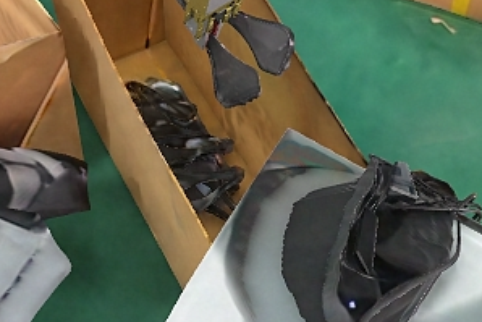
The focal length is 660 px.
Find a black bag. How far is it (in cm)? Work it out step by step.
Position in the image: (358, 249)
Edge pixels: (292, 209), (418, 306)
Size in pixels = √((418 - 292)² + (306 - 209)²) = 159 px
Actual size ≈ 20.1 cm
Distance = focal length × actual size / size in pixels = 660 × 20.1 / 159 = 83.4 cm
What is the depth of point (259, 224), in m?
0.856
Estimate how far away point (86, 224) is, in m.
1.666
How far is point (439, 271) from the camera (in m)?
0.767
